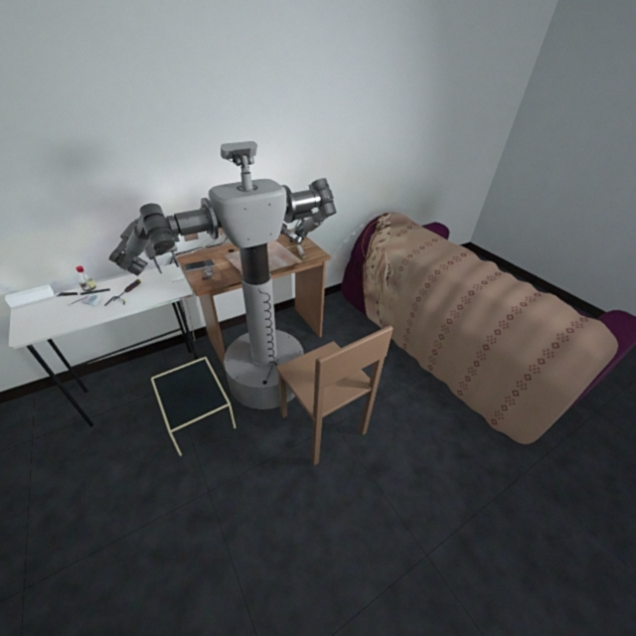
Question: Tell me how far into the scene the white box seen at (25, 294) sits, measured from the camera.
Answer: Approx. 1.71m.

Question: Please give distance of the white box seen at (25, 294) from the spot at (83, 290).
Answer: Approx. 0.25m.

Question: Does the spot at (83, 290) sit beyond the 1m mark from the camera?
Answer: Yes.

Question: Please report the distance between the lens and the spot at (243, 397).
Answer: Approx. 2.03m.

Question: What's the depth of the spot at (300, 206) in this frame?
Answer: Approx. 1.57m.

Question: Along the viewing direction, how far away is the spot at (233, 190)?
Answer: Approx. 1.40m.

